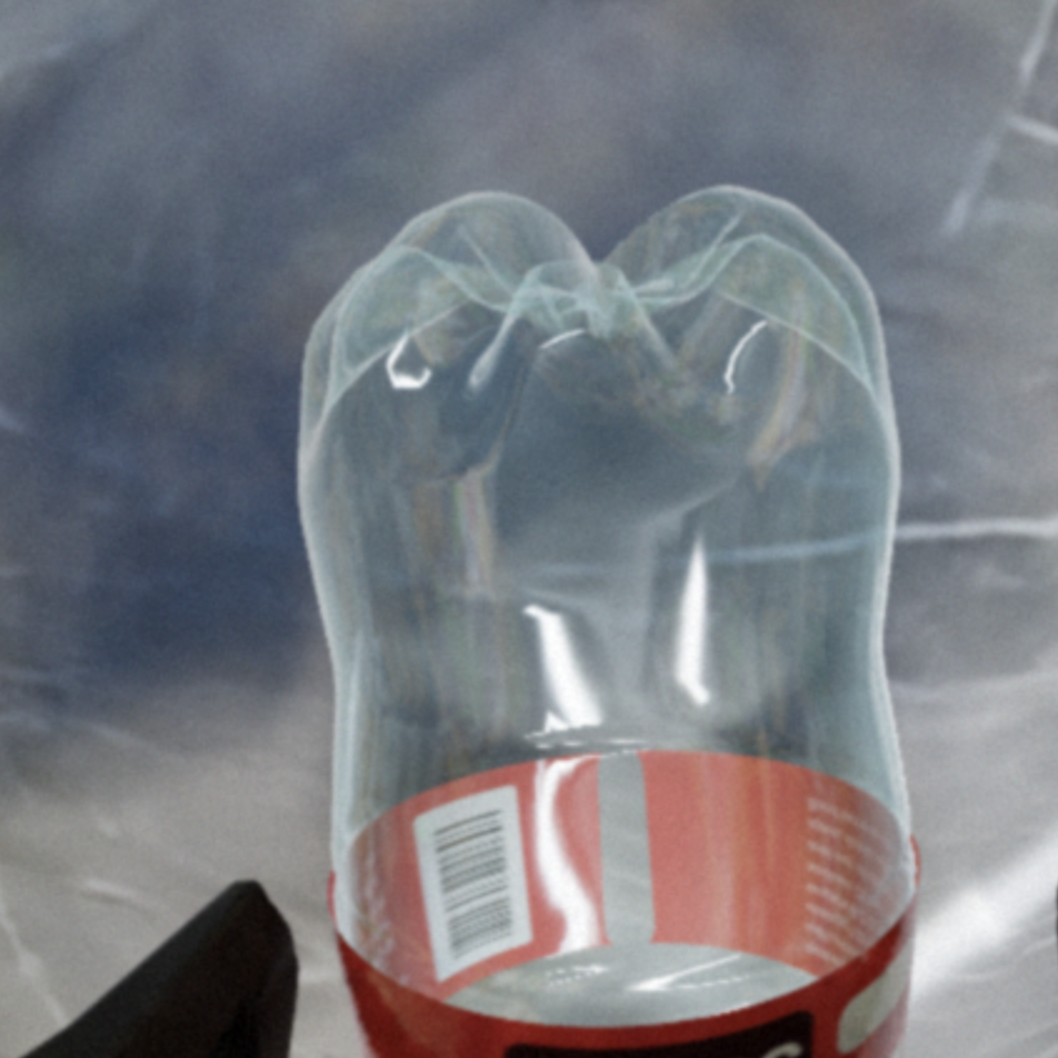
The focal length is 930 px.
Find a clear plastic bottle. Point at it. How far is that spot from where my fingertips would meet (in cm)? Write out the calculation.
Where the fingertips would meet: at (669, 928), depth: about 9.6 cm
Clear plastic bottle: at (594, 874), depth: about 6.4 cm
Ahead = object depth - fingertip depth = 6.4 - 9.6 = -3.2 cm
Right of the fingertips: about -0.7 cm
Down from the fingertips: about -2.0 cm
Total distance = sqrt(ahead^2 + right^2 + down^2) = sqrt((-3.2)^2 + (-0.7)^2 + (-2.0)^2) = 3.8 cm
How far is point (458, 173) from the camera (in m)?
0.117
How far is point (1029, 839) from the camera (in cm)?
12.6
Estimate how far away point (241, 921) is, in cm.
8.5
